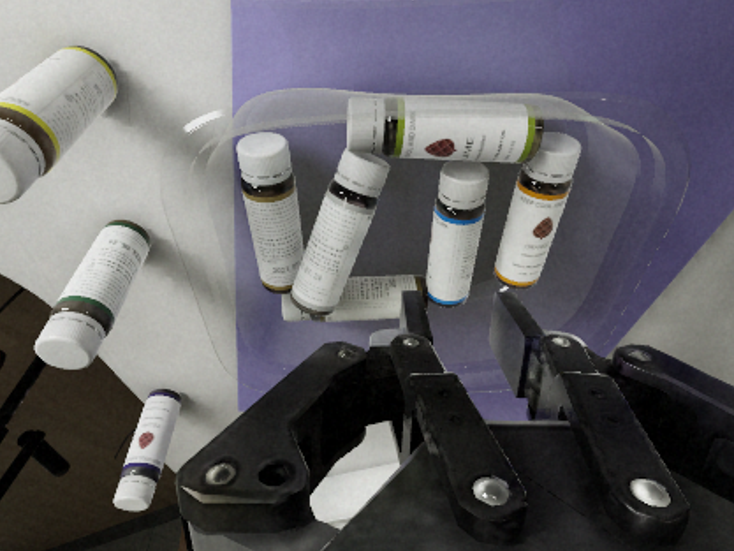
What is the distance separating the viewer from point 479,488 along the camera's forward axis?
73 millimetres

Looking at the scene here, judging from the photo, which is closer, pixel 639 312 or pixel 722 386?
pixel 722 386

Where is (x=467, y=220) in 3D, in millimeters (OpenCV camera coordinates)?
(46, -25, 211)

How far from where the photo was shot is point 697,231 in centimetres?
25.5

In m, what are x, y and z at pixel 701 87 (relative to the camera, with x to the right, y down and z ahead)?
(0.144, -0.081, 0.200)

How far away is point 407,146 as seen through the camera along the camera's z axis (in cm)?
18.5

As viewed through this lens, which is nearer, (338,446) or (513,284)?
(338,446)

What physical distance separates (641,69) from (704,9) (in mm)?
27

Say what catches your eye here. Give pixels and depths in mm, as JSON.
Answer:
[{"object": "white bottle", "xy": [462, 254], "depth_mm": 224}]

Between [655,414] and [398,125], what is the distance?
129 mm

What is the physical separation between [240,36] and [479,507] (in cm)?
18.1

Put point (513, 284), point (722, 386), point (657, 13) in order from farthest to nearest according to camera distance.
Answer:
point (513, 284)
point (657, 13)
point (722, 386)

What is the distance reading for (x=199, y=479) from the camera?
0.081 m

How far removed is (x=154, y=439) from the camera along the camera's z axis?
30.7 centimetres

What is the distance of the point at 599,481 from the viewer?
0.261ft

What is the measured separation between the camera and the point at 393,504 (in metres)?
0.080

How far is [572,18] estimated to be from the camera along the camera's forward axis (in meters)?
0.180

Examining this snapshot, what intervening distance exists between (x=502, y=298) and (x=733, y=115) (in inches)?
5.92
